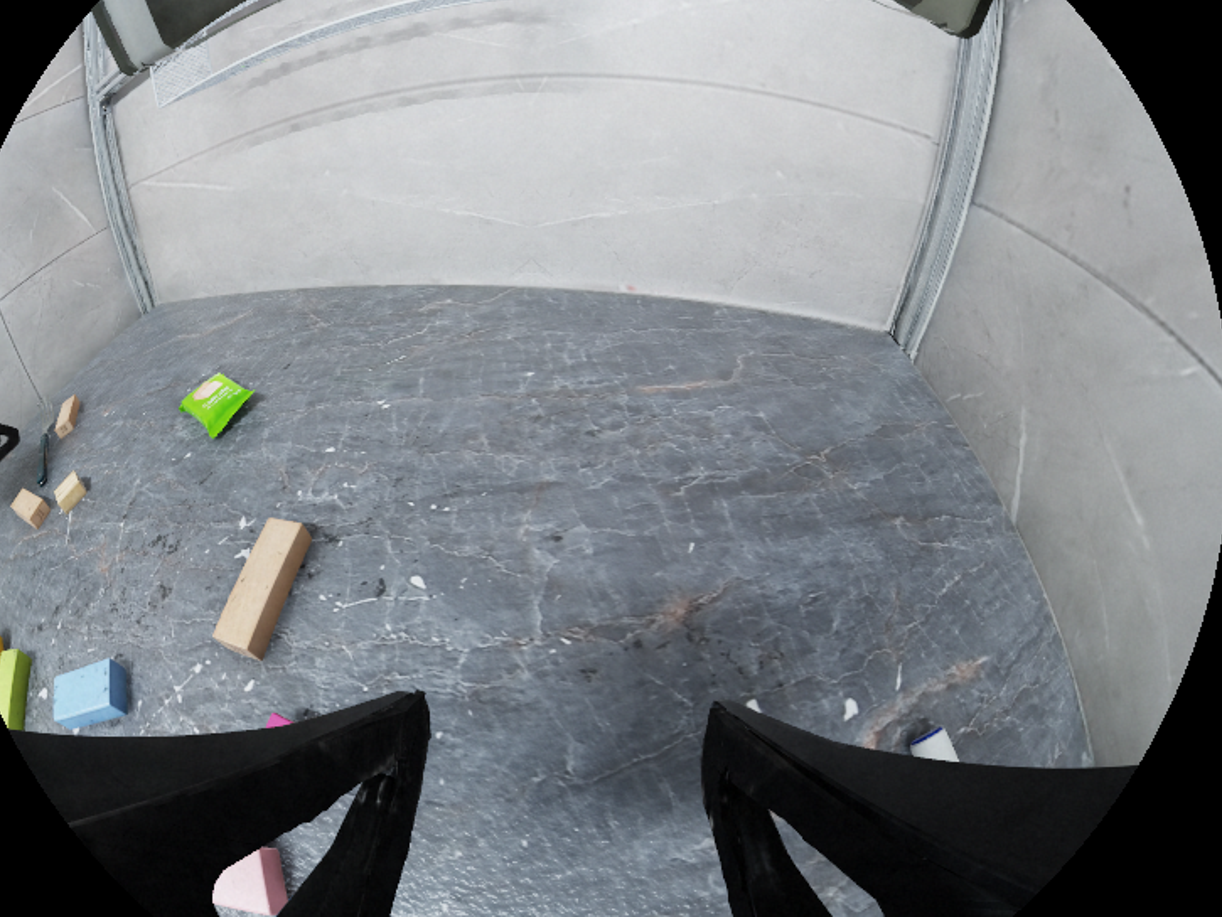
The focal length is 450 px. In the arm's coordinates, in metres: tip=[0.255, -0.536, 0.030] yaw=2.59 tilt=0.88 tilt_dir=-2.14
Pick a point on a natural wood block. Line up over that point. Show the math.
Natural wood block: pixel (265, 577)
Where the gripper would land: (566, 774)
Offset right in the picture ≈ -0.149 m
Offset up in the picture ≈ 0.067 m
Picture right, in the arm's axes = (cos(yaw), sin(yaw)) = (cos(2.59), sin(2.59)) = (-0.852, 0.524)
Picture up, in the arm's axes = (-sin(yaw), cos(yaw)) = (-0.524, -0.852)
Move = offset right × picture right + offset up × picture up = -0.149 × (-0.852, 0.524) + 0.067 × (-0.524, -0.852) = (0.092, -0.135) m
New position = tip + move = (0.255, -0.536) + (0.092, -0.135) = (0.347, -0.671) m
Length of the move = √(0.092² + (-0.135)²) = 0.163 m
Lined up already (within 0.02 m)? 0.163 ≥ 0.02, so no
